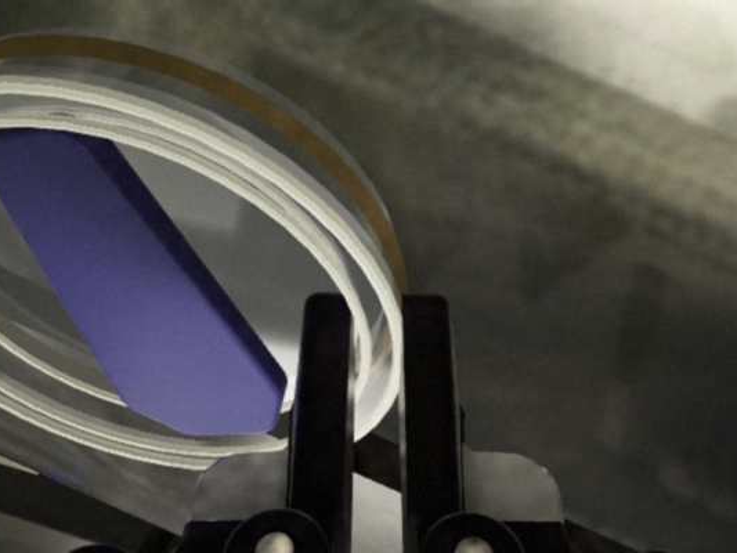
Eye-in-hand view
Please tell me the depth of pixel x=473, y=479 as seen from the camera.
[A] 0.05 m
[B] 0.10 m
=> B
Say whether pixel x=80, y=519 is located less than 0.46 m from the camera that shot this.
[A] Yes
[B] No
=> A
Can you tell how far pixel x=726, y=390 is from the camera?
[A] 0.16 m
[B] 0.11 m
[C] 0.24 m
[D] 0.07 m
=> C
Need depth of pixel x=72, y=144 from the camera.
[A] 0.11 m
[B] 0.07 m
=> A
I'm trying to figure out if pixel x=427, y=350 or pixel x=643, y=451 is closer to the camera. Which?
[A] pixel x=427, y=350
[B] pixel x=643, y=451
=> A
